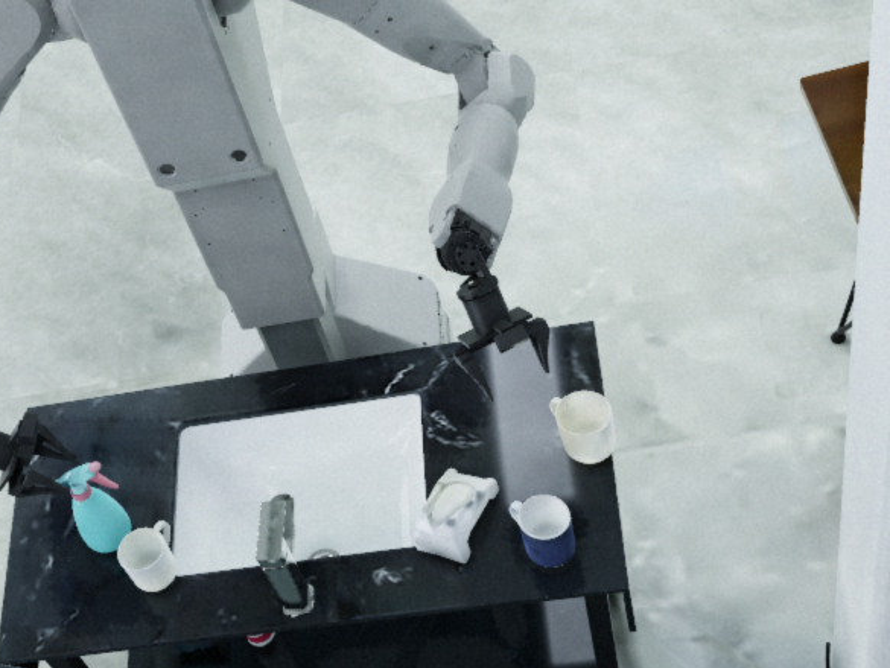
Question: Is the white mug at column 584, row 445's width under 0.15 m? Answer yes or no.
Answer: Yes.

